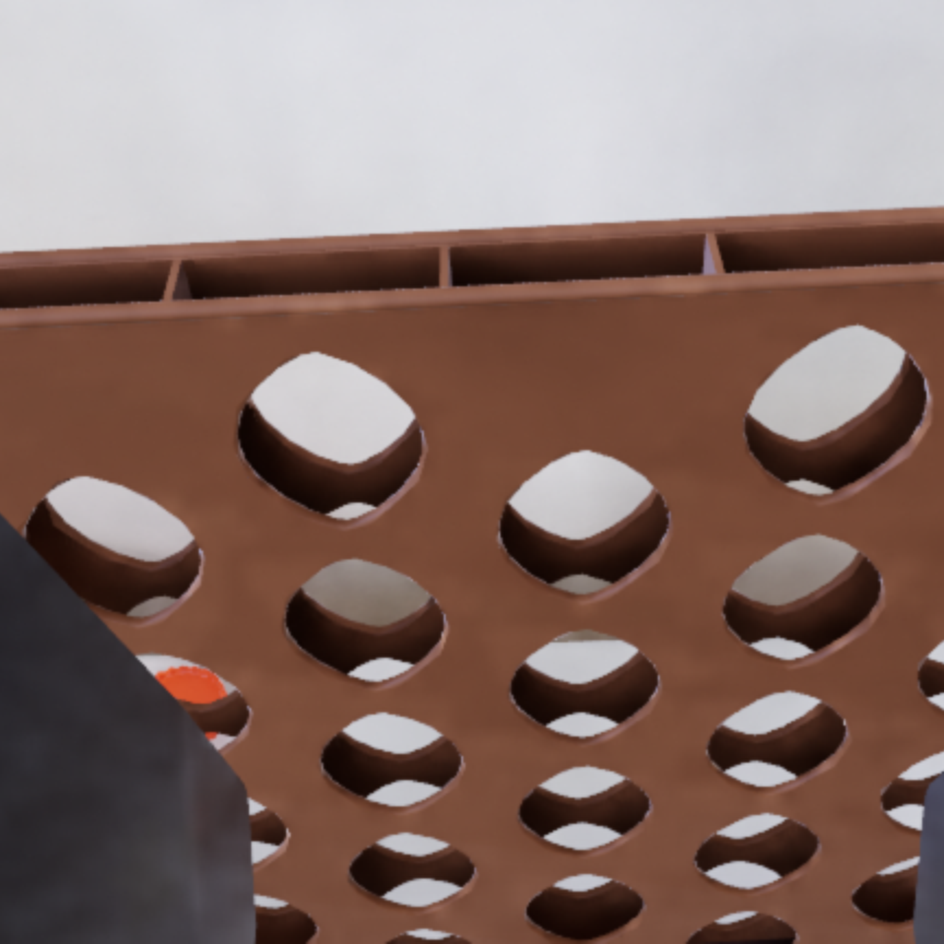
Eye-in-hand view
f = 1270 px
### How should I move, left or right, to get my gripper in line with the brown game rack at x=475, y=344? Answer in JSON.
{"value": "left"}

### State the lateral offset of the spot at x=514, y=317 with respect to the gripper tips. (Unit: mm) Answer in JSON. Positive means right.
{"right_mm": -5}

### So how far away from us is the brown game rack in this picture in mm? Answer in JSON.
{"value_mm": 158}

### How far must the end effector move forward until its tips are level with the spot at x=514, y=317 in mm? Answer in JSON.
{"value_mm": 80}

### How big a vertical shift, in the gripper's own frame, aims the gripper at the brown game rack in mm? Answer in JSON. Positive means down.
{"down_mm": -22}

